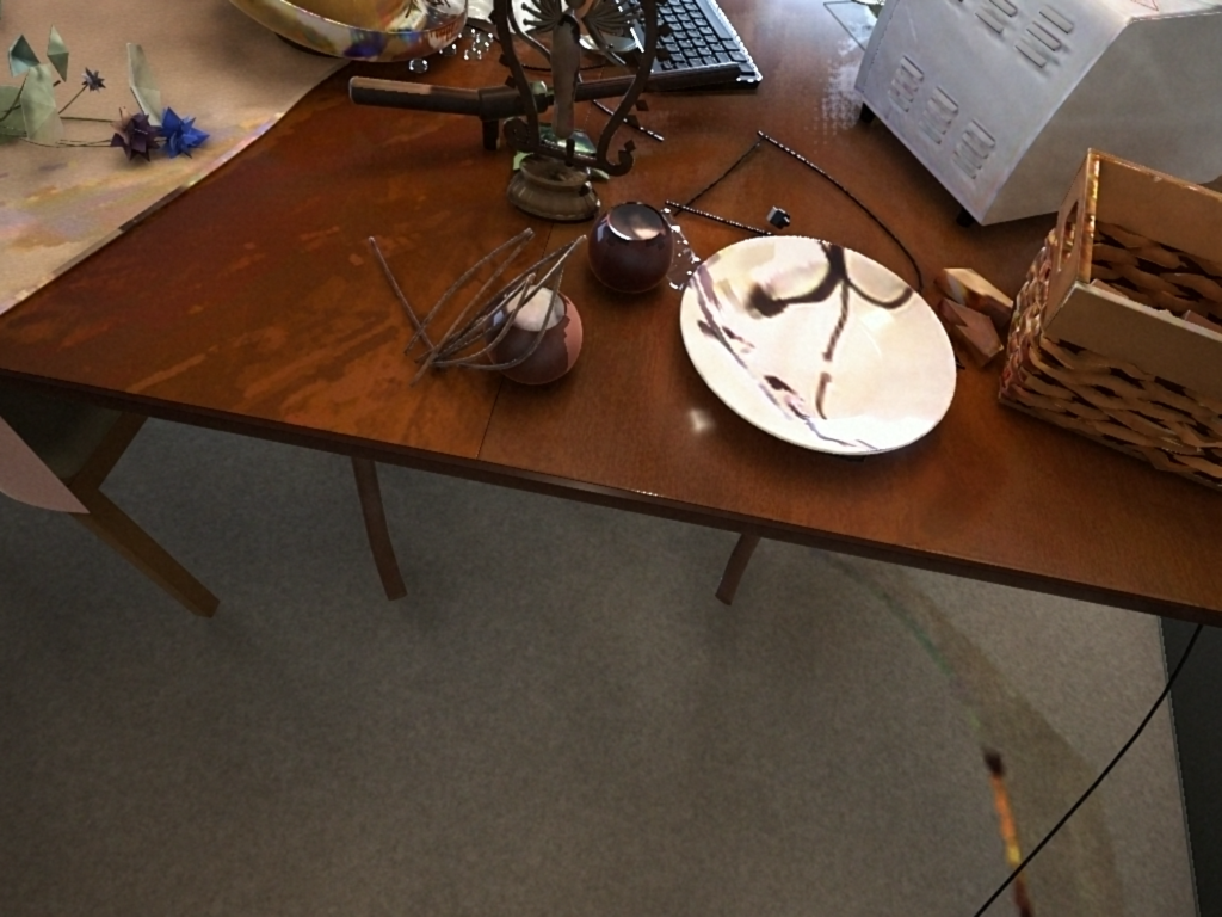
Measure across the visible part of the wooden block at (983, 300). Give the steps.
Physical span ≈ 7.2 cm
Edges: (942, 268), (1008, 319)
Apparent span = √((1008 - 942)² + (319 - 268)²) = 83 px
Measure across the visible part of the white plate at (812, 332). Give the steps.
Physical span ≈ 22.1 cm
Edges: (688, 280), (947, 410)
Apparent span = √((947 - 688)² + (410 - 280)²) = 290 px
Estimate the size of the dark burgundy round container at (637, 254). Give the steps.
Physical span ≈ 7.3 cm
Edges: (630, 202), (630, 292)
Apparent span = 292 - 202 = 90 px
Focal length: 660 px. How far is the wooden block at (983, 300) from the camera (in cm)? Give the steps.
Distance from the camera = focal length · physical span / apparent span = 660 · 7.2 / 83 = 57.3 cm
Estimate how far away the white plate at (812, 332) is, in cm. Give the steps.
Distance from the camera = focal length · physical span / apparent span = 660 · 22.1 / 290 = 50.3 cm
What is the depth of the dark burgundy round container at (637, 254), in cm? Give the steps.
Distance from the camera = focal length · physical span / apparent span = 660 · 7.3 / 90 = 53.5 cm
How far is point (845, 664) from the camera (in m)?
1.203
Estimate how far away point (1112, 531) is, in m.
0.487
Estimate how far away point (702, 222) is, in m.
0.620
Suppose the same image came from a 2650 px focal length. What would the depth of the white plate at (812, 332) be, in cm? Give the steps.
Distance from the camera = focal length · physical span / apparent span = 2650 · 22.1 / 290 = 201.9 cm
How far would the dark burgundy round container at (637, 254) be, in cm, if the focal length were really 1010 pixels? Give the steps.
Distance from the camera = focal length · physical span / apparent span = 1010 · 7.3 / 90 = 81.9 cm
